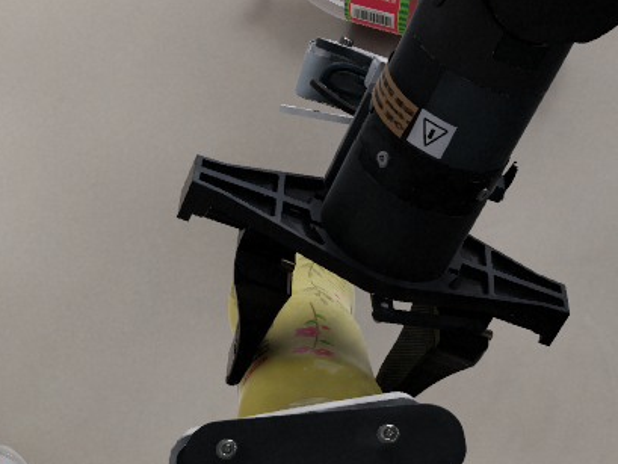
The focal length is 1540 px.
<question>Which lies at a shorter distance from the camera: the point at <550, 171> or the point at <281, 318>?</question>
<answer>The point at <281, 318></answer>
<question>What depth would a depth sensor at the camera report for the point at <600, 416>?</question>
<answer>89.7cm</answer>
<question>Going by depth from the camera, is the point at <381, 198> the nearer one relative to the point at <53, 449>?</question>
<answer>Yep</answer>
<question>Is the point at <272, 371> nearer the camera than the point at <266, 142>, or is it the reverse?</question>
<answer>The point at <272, 371></answer>
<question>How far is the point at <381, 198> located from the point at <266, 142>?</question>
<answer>46.0cm</answer>
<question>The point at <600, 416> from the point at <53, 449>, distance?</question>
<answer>31.8cm</answer>
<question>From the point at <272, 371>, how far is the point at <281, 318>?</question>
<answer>5.3cm</answer>
